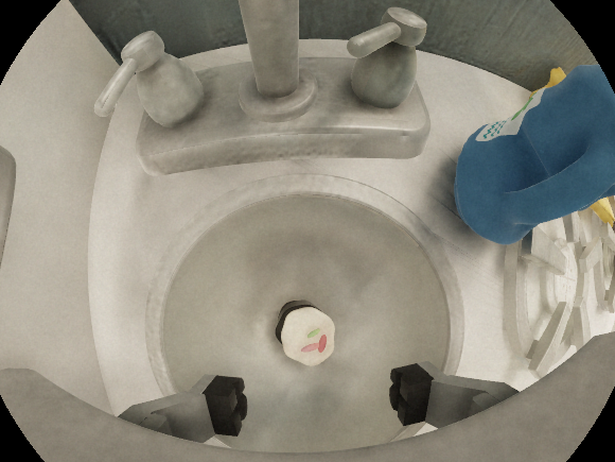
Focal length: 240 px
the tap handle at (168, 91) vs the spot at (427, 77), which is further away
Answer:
spot at (427, 77)
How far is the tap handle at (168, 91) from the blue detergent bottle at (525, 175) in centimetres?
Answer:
14.3
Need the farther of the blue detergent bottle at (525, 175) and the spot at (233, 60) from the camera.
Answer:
spot at (233, 60)
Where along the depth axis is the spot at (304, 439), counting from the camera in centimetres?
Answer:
10.0
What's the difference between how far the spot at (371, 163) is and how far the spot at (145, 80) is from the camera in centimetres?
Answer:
4.4
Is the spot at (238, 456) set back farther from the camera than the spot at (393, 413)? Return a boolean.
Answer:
false
